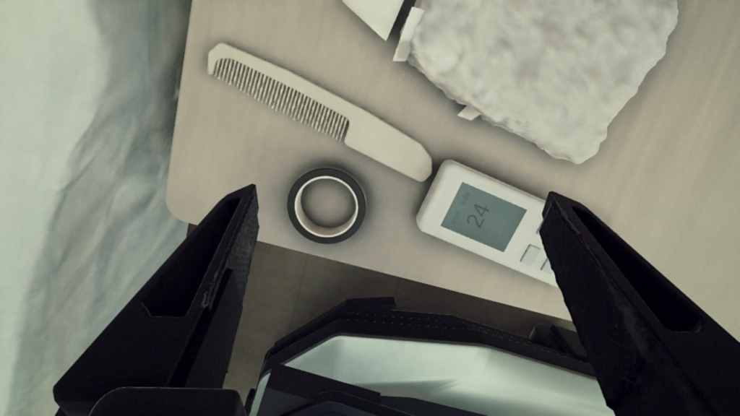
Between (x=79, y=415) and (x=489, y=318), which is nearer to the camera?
(x=79, y=415)

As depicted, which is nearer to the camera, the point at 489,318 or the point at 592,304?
the point at 592,304

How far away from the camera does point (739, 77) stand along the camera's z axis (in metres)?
0.276

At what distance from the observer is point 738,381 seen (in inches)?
2.54

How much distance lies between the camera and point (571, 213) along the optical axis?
11.0cm

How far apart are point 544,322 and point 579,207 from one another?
33.76 inches

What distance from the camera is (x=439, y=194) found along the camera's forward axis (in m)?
0.279

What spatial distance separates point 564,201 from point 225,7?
0.799 feet

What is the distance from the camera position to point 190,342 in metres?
0.071

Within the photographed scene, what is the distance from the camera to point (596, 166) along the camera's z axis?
0.959 ft

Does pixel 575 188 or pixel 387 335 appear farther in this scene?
pixel 387 335

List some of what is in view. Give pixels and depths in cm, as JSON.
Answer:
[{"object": "comb", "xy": [367, 126], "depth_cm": 28.2}, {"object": "remote control", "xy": [491, 224], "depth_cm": 28.3}]

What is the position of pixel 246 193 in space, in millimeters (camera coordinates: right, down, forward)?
(-34, -4, 115)

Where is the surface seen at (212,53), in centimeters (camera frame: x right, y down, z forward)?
(-10.0, -9.8, 27.0)

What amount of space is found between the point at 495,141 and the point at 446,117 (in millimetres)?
38

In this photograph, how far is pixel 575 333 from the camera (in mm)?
800

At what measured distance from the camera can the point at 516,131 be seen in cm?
25.9

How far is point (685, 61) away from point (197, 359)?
33.1 centimetres
